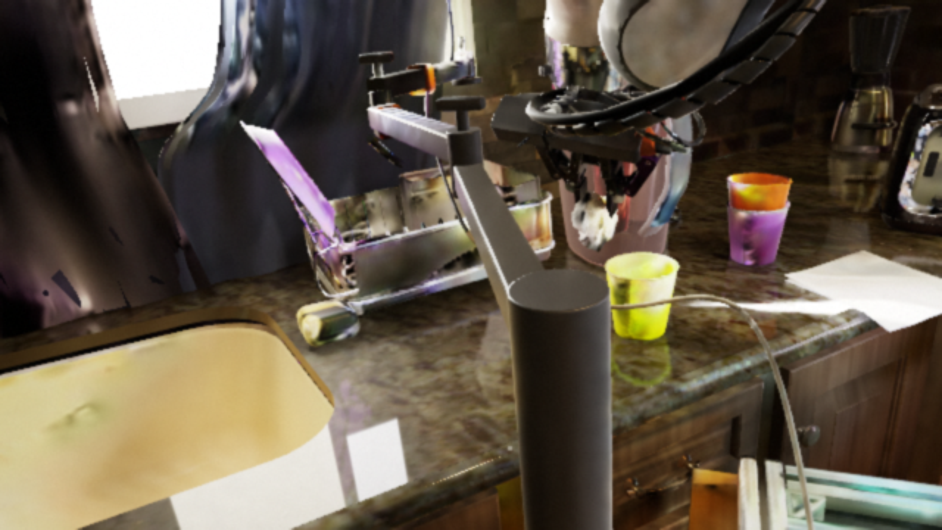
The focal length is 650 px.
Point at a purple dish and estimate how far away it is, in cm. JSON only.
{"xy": [275, 150], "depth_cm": 73.3}
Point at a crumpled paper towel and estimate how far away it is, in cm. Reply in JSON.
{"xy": [595, 225], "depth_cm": 70.9}
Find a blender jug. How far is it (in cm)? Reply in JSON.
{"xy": [879, 24], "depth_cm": 129.0}
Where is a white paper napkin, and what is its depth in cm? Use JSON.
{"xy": [863, 287], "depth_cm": 82.3}
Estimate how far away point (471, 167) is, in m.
0.435
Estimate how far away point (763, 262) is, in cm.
91.4
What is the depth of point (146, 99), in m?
0.921
